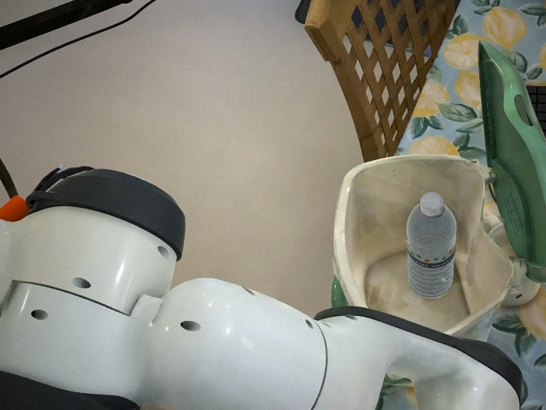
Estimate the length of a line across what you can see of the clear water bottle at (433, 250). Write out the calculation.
Actual size ~ 6.3 cm
Endpoints: (407, 250), (455, 250)
Size in pixels = 455 - 407 = 48 px
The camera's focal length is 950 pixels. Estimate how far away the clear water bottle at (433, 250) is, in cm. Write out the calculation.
Distance = focal length * actual size / size in pixels = 950 * 6.3 / 48 = 124.7 cm
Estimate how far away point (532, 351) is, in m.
1.29
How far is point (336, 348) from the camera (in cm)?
69.9
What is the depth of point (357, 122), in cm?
159.2
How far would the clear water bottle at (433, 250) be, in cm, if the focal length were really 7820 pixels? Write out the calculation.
Distance = focal length * actual size / size in pixels = 7820 * 6.3 / 48 = 1026.4 cm
